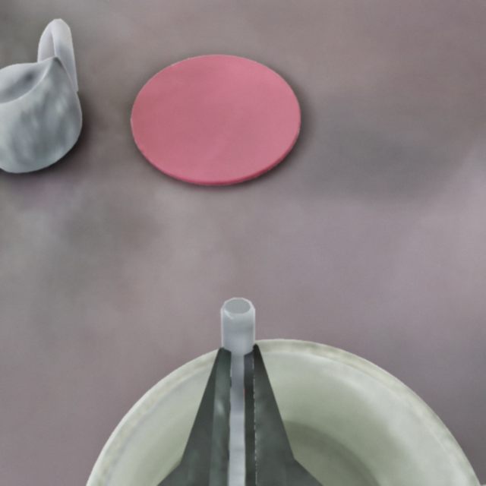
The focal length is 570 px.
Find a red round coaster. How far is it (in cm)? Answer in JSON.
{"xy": [178, 128], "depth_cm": 30.2}
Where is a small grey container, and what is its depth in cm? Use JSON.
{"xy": [24, 112], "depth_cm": 26.3}
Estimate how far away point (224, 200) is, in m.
0.283
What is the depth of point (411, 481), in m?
0.175
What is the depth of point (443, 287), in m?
0.260
